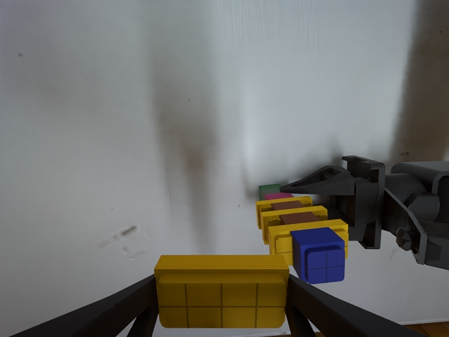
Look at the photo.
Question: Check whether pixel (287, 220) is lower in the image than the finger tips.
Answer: No.

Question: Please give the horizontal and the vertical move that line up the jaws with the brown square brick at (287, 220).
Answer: Right 5.9 cm, then up 1.0 cm.

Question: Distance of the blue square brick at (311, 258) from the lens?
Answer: 12.0 cm.

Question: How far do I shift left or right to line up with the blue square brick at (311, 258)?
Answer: Right 6.2 cm.

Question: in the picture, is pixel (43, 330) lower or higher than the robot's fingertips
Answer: Lower.

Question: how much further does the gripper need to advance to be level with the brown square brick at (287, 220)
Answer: 6.7 cm.

